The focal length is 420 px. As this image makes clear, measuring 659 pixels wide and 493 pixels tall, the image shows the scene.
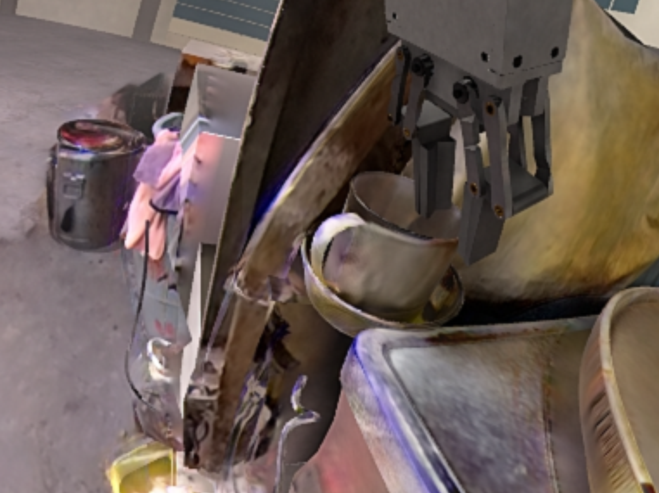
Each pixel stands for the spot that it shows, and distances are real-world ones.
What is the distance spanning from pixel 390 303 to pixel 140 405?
82.1cm

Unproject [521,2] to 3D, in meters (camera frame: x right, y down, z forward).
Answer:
(0.067, -0.085, 0.117)

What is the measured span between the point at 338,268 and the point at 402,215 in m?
0.086

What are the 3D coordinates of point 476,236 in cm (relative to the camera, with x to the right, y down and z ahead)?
(8.1, -0.5, 22.0)

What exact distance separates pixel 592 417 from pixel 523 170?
0.146 metres

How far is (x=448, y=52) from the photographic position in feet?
0.523

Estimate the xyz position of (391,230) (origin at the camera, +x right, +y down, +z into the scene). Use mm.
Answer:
(40, -10, 264)

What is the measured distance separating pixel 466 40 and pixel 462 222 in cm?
10.9

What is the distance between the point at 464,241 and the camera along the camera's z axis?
235 mm

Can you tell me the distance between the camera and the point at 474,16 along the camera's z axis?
134 mm

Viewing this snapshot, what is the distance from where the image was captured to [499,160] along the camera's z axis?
165 mm

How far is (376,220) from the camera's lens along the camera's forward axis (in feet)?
0.877

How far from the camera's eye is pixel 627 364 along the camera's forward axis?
0.785 ft

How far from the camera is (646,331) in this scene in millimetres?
293

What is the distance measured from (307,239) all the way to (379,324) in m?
0.097

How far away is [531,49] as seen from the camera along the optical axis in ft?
0.437

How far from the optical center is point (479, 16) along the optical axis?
0.430 ft
